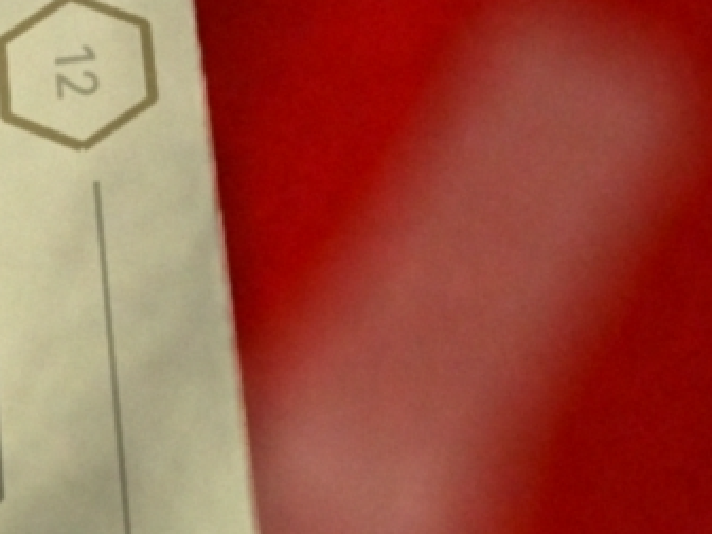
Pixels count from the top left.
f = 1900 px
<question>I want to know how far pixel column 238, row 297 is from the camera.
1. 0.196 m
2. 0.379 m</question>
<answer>1</answer>
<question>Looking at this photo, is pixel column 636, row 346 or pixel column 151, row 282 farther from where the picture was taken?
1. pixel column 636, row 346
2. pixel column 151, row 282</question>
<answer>1</answer>
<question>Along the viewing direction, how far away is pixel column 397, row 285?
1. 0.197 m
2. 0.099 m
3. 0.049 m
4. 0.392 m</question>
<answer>1</answer>
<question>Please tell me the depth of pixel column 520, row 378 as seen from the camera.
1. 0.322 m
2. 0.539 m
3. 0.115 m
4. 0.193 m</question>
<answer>4</answer>
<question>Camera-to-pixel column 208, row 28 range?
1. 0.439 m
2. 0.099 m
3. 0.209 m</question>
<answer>3</answer>
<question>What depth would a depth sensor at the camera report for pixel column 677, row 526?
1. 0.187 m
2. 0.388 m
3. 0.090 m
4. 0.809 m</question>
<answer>1</answer>
